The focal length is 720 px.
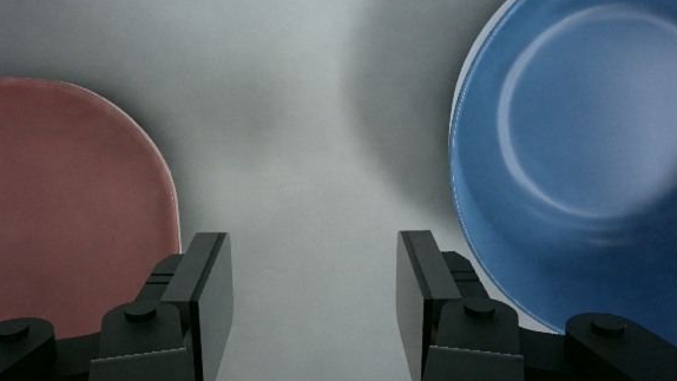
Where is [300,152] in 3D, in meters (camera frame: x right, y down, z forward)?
(-0.013, -0.013, 0.252)

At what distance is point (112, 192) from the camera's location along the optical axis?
25.8 centimetres

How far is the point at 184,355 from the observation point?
0.093 meters

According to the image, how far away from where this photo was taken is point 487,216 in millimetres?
235

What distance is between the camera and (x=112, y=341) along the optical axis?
10.6 centimetres

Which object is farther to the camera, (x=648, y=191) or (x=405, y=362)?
(x=405, y=362)

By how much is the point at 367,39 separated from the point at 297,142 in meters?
0.043

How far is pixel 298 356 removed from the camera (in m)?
0.274

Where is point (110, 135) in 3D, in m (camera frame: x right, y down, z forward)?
(-0.080, -0.019, 0.249)

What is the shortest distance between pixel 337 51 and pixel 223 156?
0.055 metres

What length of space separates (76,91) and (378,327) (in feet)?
0.440

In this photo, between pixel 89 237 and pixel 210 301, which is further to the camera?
pixel 89 237

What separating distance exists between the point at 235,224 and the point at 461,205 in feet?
0.321

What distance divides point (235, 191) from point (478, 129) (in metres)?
0.088

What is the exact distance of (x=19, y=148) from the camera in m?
0.256

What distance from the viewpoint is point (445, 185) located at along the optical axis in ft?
0.823

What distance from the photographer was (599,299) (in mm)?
222

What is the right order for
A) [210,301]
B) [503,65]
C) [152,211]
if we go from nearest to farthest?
[210,301]
[503,65]
[152,211]

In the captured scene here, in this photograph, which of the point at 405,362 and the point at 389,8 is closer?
the point at 389,8

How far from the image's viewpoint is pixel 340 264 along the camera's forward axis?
0.262 meters

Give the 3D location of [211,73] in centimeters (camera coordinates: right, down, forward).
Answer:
(-4.4, -4.0, 24.7)

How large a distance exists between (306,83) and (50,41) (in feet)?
0.298

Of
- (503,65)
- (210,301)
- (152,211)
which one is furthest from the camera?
(152,211)
